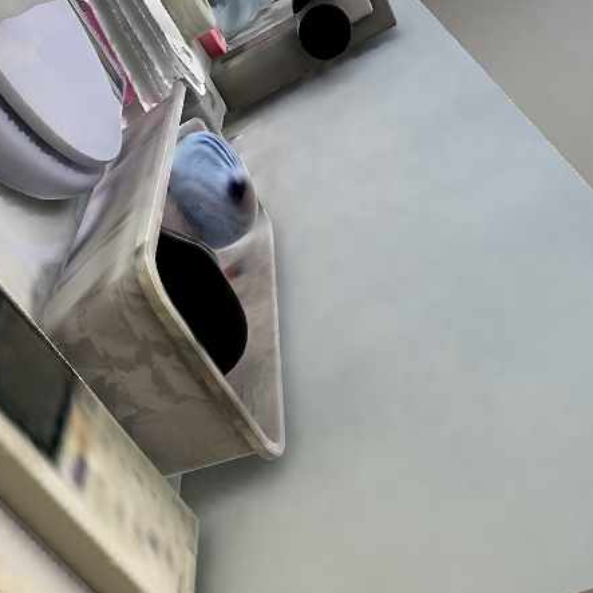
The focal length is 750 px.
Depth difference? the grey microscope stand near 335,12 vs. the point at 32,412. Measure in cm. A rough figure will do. The gap is 45cm.
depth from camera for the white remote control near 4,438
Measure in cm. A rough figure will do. Roughly 23cm from the viewpoint.
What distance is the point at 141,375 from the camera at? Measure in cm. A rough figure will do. The depth is 32cm.
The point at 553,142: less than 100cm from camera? no
